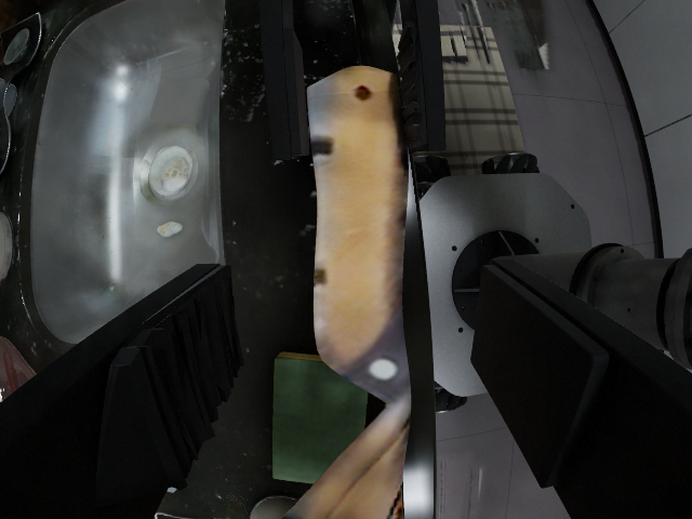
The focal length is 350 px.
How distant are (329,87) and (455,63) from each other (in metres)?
1.208

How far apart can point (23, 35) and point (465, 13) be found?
4.627ft

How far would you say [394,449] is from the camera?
107 mm

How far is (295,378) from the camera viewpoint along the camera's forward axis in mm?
245

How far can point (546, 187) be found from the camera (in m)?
0.757

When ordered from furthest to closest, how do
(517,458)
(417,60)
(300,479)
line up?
(517,458)
(300,479)
(417,60)

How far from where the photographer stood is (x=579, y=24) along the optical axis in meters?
1.076

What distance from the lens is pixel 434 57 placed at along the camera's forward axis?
3.92 inches

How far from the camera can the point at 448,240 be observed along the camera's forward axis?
76.0 centimetres

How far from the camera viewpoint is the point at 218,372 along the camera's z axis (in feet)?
0.230

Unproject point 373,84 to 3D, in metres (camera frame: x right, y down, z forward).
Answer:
(0.012, -0.074, 0.134)

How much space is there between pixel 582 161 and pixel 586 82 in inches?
15.00

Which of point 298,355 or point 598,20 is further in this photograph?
point 598,20

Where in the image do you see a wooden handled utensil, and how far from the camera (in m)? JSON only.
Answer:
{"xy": [367, 263], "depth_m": 0.122}

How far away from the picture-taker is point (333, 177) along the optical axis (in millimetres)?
127

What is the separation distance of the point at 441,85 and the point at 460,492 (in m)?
1.388

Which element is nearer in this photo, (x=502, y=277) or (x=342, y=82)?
(x=502, y=277)

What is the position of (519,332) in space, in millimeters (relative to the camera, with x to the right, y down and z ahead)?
(33, 14, 59)
